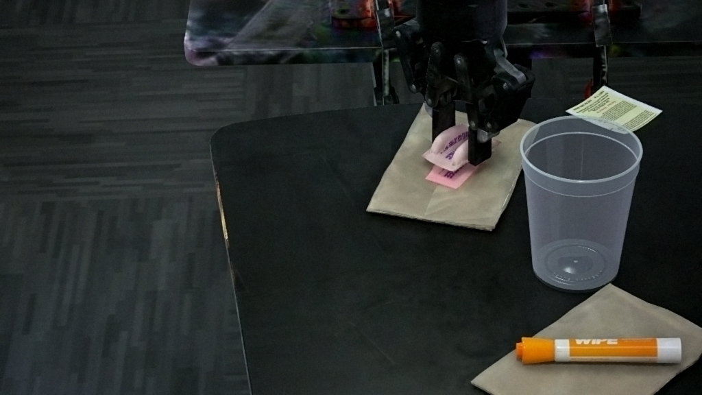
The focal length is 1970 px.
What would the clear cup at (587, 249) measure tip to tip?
0.14m
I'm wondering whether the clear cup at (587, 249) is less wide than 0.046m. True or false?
False
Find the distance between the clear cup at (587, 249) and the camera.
1.50m
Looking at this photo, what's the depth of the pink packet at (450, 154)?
1.65m
